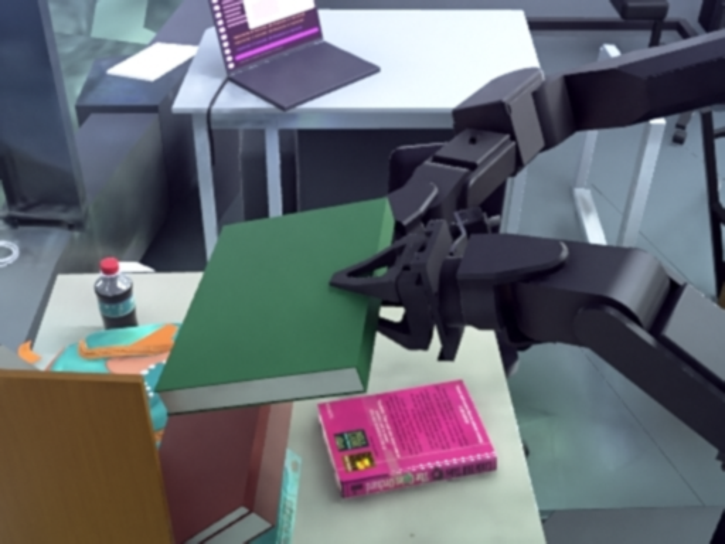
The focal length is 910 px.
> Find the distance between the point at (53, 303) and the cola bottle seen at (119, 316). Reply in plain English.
The straight-line distance between the point at (53, 303) and the cola bottle seen at (119, 316) is 0.6 ft.
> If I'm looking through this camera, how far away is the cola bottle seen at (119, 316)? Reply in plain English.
Measured from the camera, the cola bottle seen at (119, 316) is 4.9 ft away.
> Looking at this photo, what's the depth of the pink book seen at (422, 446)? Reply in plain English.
From the viewpoint of this photo, the pink book seen at (422, 446) is 4.4 ft away.
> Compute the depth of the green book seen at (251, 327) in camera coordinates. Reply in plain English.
The green book seen at (251, 327) appears at a camera distance of 2.5 ft.
